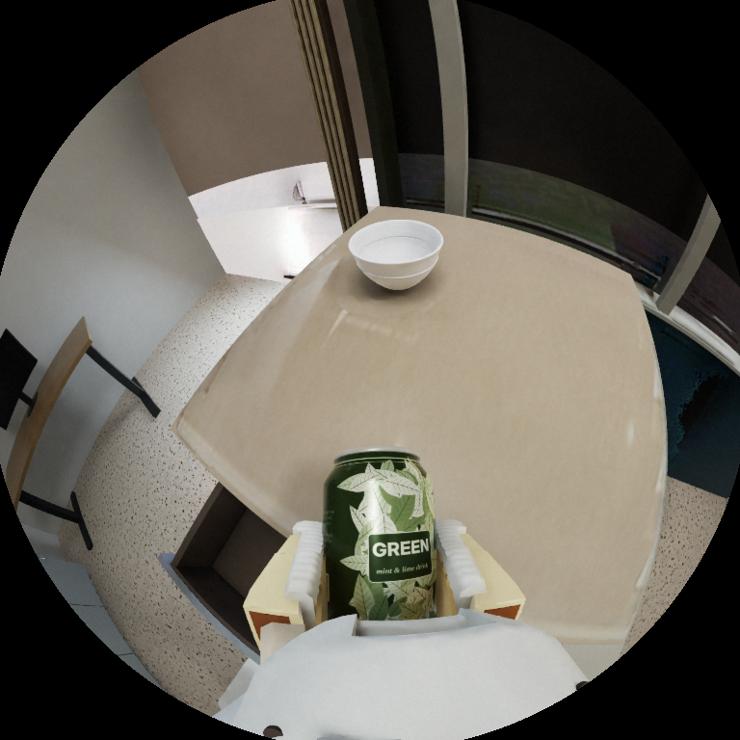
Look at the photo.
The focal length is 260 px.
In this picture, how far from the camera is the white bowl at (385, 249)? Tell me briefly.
Approximately 37.0 cm.

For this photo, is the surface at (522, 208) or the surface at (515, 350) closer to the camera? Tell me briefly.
Should be the surface at (515, 350).

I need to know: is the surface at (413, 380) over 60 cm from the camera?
no

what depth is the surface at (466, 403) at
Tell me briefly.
That's 24.3 cm.

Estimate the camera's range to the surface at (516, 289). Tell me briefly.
That's 32.2 cm.

